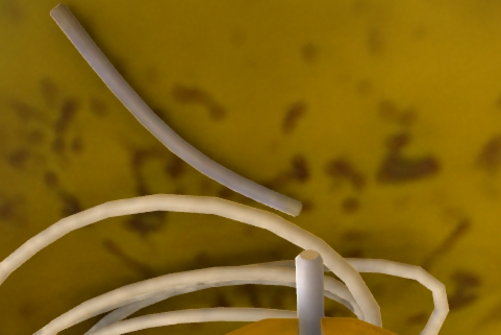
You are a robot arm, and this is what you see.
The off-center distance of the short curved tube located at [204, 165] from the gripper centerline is 2.1 centimetres left.
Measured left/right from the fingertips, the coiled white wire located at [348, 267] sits 0.7 centimetres right.
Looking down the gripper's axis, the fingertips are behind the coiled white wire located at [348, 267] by 2.6 centimetres.
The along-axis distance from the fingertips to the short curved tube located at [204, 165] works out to 5.8 centimetres.
